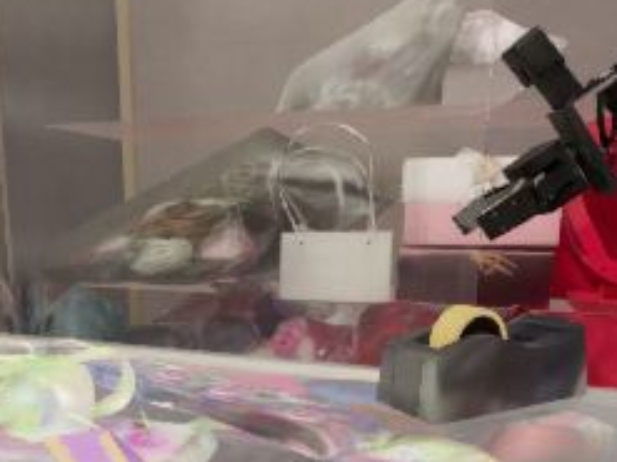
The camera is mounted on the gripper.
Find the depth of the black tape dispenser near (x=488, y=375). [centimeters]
38.3 cm
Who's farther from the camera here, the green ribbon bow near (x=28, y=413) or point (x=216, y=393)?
point (x=216, y=393)
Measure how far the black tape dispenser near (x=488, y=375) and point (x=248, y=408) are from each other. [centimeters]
15.3 cm
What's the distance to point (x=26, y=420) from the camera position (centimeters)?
26.7 cm
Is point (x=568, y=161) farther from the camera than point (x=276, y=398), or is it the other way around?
point (x=568, y=161)
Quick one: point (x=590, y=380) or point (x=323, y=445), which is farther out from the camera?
point (x=590, y=380)
